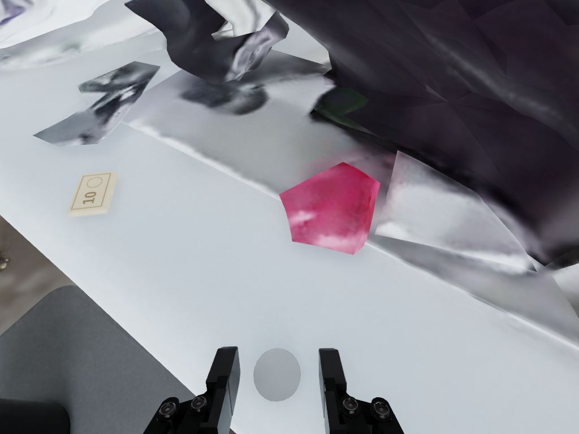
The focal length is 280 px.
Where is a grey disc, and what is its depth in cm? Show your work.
Location: (276, 378)
Edges: (259, 357), (294, 392)
Size in the image = sqrt((294 - 259)**2 + (392 - 357)**2) = 49 px
Physical size ~ 2.3 cm
Depth = focal length * physical size / size in the image = 280 * 2.3 / 49 = 13.1 cm
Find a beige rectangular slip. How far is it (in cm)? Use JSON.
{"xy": [89, 192], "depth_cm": 19.9}
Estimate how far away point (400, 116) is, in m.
0.232
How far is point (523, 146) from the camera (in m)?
0.197
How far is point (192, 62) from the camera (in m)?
0.276
